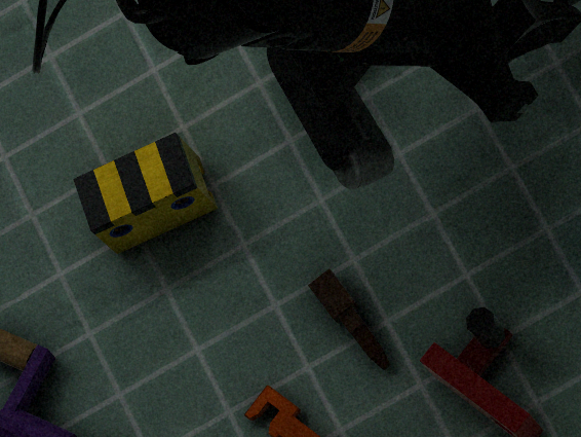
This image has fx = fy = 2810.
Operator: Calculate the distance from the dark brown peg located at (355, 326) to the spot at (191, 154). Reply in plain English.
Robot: Close to 0.4 feet.
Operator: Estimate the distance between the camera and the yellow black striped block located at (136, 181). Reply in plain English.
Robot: I'd say 4.8 feet.
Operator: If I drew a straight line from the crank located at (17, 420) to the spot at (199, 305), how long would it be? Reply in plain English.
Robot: That's roughly 0.4 feet.
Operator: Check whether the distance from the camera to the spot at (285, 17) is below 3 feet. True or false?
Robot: false
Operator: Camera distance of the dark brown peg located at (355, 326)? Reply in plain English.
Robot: Depth: 4.7 feet.
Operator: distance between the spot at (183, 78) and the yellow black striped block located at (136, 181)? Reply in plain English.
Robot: My estimate is 0.3 feet.
